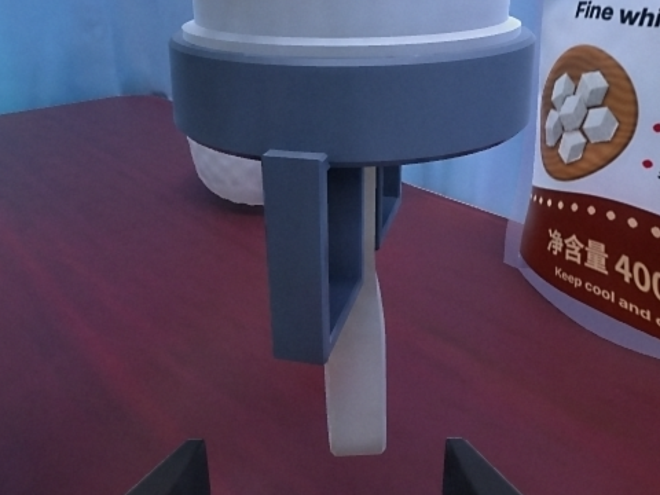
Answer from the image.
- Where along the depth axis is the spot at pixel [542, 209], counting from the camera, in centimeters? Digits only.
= 28.6
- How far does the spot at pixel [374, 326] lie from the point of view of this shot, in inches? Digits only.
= 4.0
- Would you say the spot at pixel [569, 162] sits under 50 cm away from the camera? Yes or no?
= Yes
